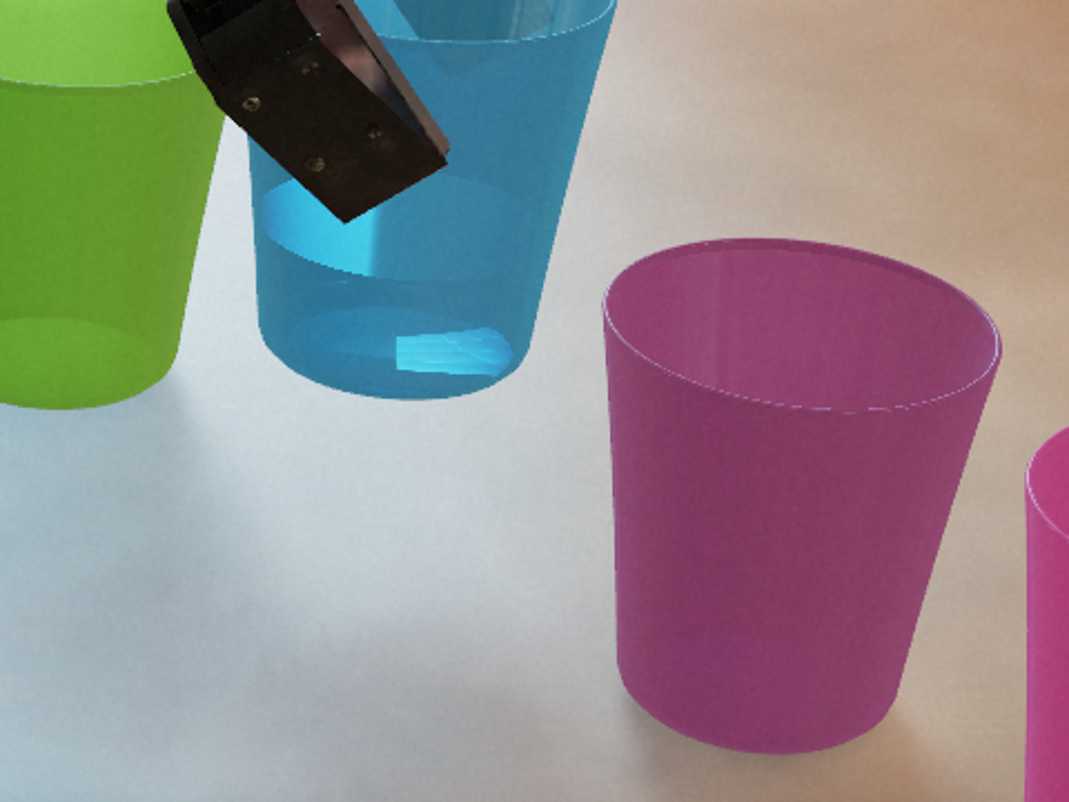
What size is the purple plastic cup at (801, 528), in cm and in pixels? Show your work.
Physical size ≈ 10.6 cm
Edges: (801, 240), (801, 752)
Size in pixels = 752 − 240 = 512 px
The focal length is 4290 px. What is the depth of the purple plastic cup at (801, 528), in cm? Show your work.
Distance = focal length × physical size ÷ size in pixels = 4290 × 10.6 ÷ 512 = 88.8 cm
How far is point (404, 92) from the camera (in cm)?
83.8
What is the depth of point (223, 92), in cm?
82.7
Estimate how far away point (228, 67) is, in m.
0.83
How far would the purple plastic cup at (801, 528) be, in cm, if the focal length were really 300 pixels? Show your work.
Distance = focal length × physical size ÷ size in pixels = 300 × 10.6 ÷ 512 = 6.2 cm
